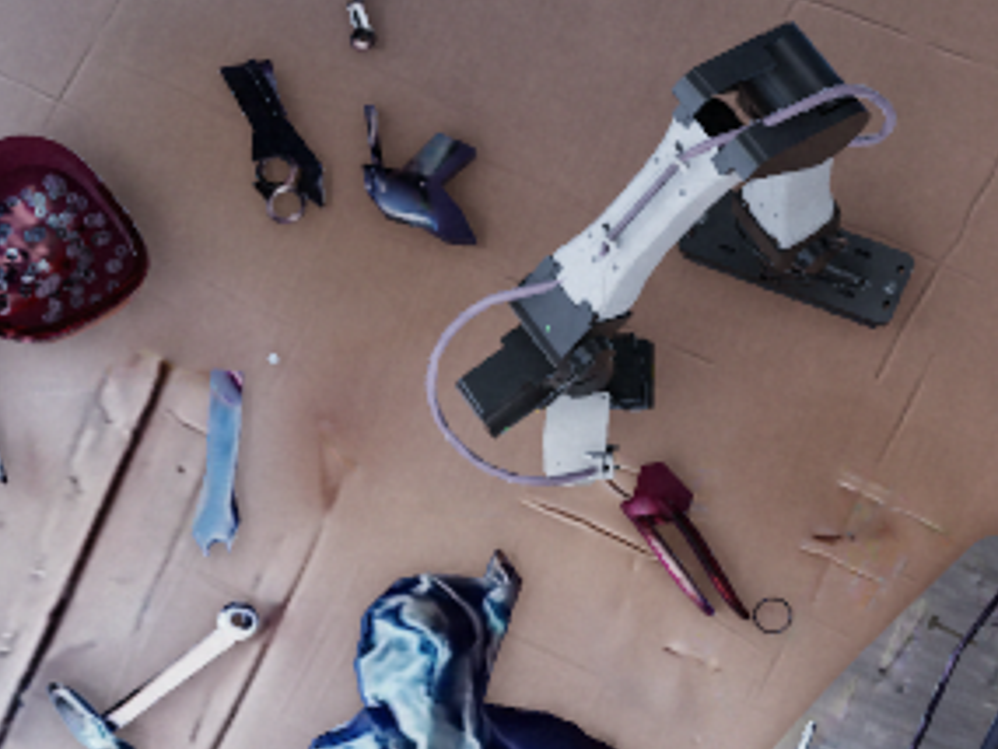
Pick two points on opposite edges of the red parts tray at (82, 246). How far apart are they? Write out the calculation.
True size ≈ 19.0 cm
Opposite edges: (57, 144), (57, 342)
Apparent size = 342 - 144 = 198 px
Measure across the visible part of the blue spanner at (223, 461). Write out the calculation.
True size ≈ 16.0 cm
Opposite edges: (214, 541), (234, 371)
Apparent size = √((234 - 214)² + (541 - 371)²) = 171 px
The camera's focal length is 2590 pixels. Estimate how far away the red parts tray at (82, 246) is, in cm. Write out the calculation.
Depth = focal length · true size / apparent size = 2590 · 19.0 / 198 = 248.5 cm
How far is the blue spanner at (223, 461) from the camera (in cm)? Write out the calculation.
Depth = focal length · true size / apparent size = 2590 · 16.0 / 171 = 242.3 cm
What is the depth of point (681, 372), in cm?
229.9
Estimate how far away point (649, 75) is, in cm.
237.5
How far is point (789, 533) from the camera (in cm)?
225.0
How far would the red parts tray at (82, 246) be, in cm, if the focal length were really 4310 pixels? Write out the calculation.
Depth = focal length · true size / apparent size = 4310 · 19.0 / 198 = 413.6 cm
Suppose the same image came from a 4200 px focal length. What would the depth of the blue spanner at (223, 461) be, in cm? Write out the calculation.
Depth = focal length · true size / apparent size = 4200 · 16.0 / 171 = 393.0 cm
